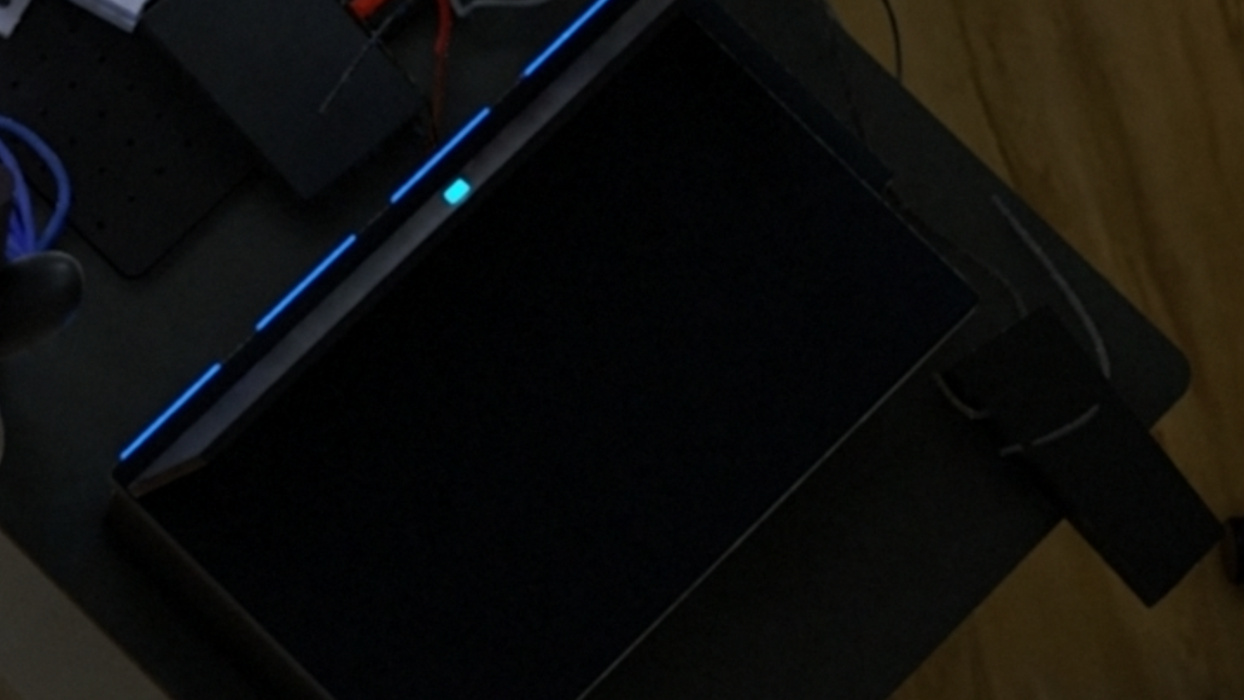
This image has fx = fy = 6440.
the black rectangular electronics at (579, 325) real width: 0.3 m.
est. length of the black rectangular electronics at (579, 325): 0.5 m.
estimated depth of the black rectangular electronics at (579, 325): 3.8 m.
